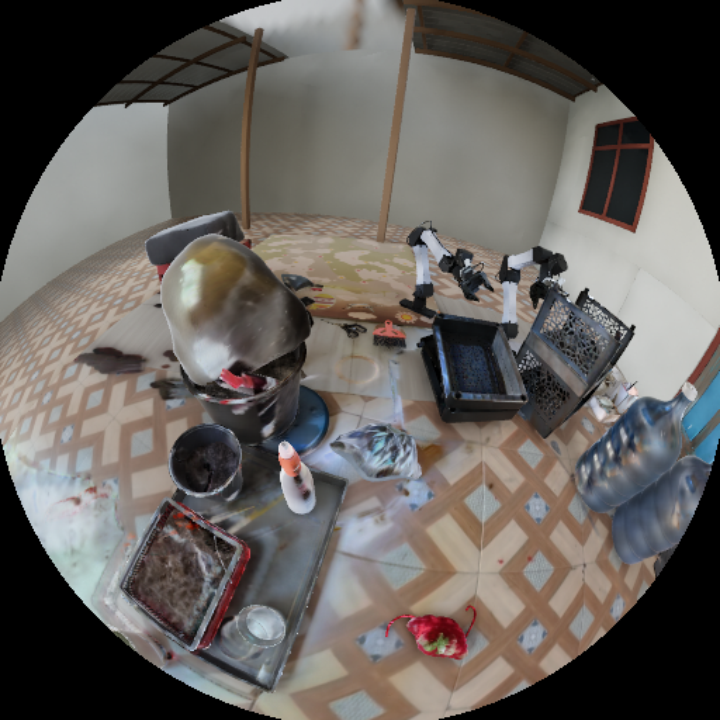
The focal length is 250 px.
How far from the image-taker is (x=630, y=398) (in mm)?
759

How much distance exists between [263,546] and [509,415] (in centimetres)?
82.1

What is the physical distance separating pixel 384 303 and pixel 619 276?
202.6cm

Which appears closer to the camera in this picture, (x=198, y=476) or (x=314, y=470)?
(x=198, y=476)

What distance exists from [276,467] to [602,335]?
0.961 metres

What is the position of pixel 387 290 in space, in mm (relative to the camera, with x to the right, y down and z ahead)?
(160, -406, 1437)

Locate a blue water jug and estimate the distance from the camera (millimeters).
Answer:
(630, 438), 393 millimeters

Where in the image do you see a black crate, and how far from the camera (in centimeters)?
(506, 374), 80.5 centimeters

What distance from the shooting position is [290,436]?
642 millimetres

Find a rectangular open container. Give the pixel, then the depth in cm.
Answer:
(179, 563), 31.7 cm

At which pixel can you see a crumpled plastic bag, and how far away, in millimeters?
(376, 456), 524 millimeters

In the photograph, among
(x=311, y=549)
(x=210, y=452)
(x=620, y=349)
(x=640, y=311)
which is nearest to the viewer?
(x=311, y=549)

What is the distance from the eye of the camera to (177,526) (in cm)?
38.0

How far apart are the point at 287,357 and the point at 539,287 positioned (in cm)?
86.5

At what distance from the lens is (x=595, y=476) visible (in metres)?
0.490

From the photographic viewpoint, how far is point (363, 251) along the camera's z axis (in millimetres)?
2005

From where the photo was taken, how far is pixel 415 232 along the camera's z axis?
1.084 meters

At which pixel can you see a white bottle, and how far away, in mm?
(294, 471), 404 mm

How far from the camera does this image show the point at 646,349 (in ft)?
2.981

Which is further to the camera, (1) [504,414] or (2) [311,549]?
(1) [504,414]

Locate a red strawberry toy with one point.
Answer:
(438, 634)

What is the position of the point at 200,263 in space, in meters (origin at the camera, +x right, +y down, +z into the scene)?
(-0.323, -0.195, 0.417)

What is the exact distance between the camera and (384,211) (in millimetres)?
2091
